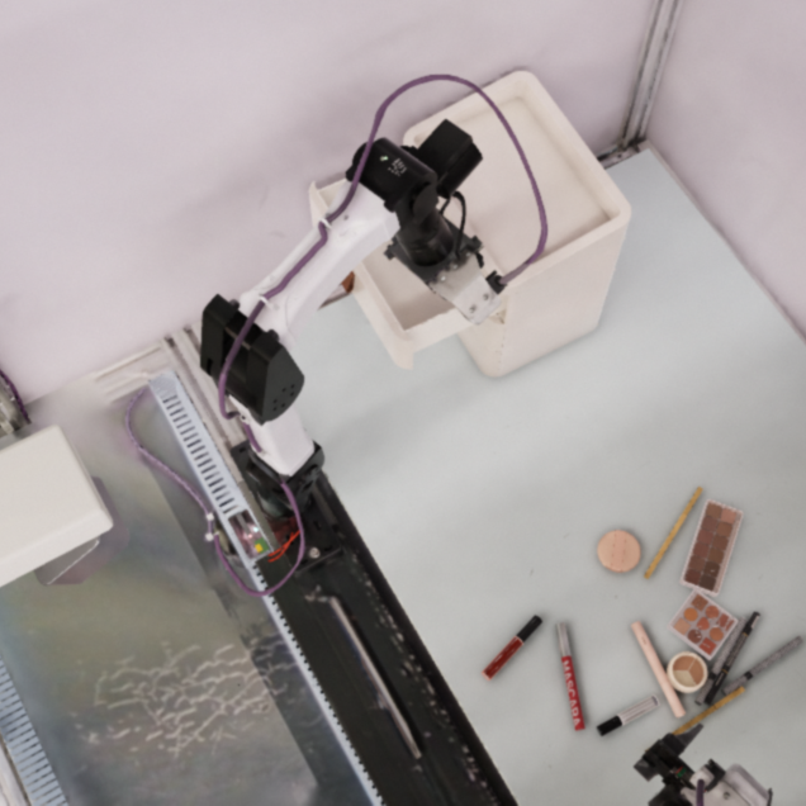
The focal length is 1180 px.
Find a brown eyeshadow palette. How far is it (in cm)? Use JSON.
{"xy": [721, 534], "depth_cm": 159.0}
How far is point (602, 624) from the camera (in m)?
1.542
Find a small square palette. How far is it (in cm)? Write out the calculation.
Pixel: (690, 620)
Edges: (680, 607), (724, 640)
Apparent span = √((724 − 680)² + (640 − 607)²) = 55 px
Physical span ≈ 6.9 cm
Depth = focal length × physical span ÷ apparent span = 1180 × 6.9 ÷ 55 = 148.0 cm
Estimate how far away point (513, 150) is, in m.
1.556
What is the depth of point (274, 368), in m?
1.162
